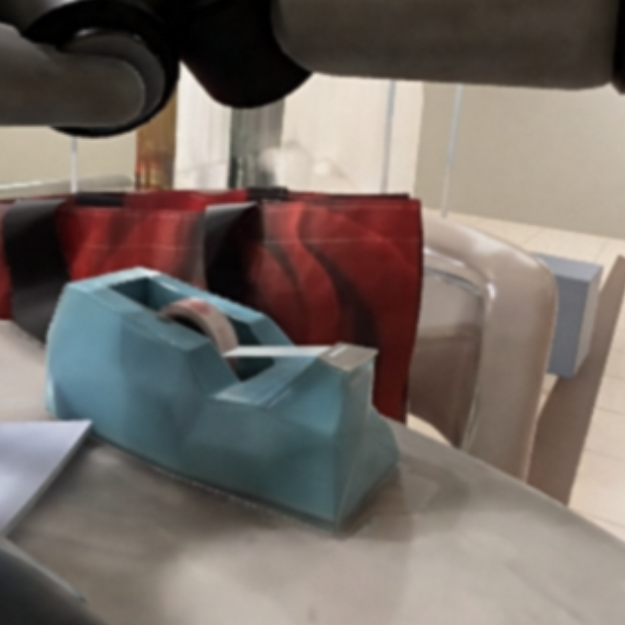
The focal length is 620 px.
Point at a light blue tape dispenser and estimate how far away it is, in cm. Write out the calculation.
Position in the image: (145, 400)
Edge pixels: (47, 332), (399, 458)
Apparent size = sqrt((399 - 47)^2 + (458 - 332)^2) = 374 px
True size: about 16.7 cm
Distance from the camera = focal length * true size / apparent size = 620 * 16.7 / 374 = 27.7 cm
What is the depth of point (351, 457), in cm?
24.0
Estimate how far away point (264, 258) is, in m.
0.417
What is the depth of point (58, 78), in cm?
20.2
